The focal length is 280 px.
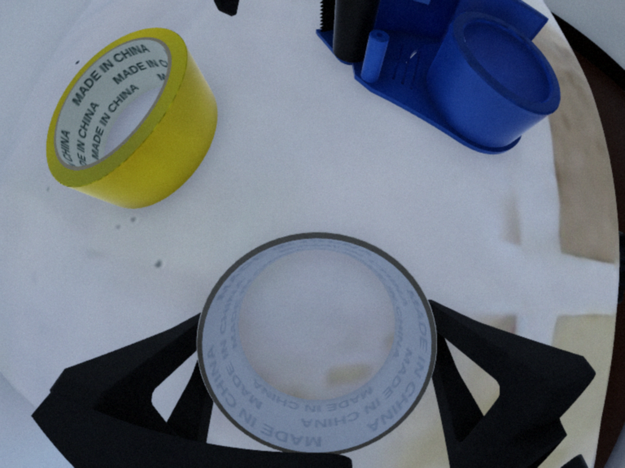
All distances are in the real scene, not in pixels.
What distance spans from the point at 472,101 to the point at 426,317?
0.104 m

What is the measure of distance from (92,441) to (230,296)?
0.076 metres

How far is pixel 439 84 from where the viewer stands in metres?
0.123

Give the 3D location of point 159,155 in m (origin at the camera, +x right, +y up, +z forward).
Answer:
(-0.067, 0.035, 0.105)

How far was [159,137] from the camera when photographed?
9.8 cm

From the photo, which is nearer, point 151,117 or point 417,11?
point 151,117

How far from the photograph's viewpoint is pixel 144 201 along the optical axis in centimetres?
12.7

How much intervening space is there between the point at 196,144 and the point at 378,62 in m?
0.102

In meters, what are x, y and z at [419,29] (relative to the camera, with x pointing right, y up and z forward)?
(0.073, 0.139, 0.140)

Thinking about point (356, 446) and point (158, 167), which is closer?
point (356, 446)

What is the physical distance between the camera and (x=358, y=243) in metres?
0.085

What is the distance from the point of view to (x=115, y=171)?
92mm

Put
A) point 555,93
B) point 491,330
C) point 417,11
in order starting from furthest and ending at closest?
1. point 417,11
2. point 555,93
3. point 491,330

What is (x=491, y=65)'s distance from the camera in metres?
0.134

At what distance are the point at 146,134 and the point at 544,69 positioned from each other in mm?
205

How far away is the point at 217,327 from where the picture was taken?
0.096m

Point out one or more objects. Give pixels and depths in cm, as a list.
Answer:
- yellow tape roll (150, 170): 10.7 cm
- white tape ring (233, 378): 9.9 cm

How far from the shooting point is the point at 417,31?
0.142 metres
